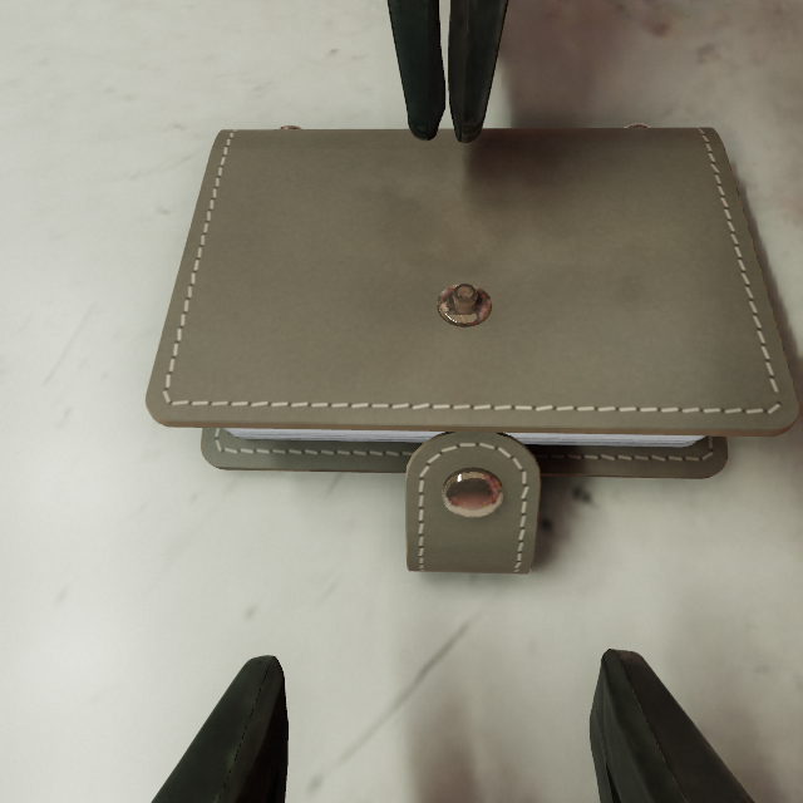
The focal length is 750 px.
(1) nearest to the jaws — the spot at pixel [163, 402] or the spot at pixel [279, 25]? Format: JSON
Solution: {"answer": "spot at pixel [163, 402]"}
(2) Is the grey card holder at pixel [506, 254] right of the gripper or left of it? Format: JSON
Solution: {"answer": "right"}
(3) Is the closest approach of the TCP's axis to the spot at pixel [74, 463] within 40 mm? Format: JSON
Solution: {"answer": false}
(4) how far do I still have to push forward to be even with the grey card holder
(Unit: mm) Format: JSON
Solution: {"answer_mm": 65}
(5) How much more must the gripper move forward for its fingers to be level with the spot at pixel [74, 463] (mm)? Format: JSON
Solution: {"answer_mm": 58}
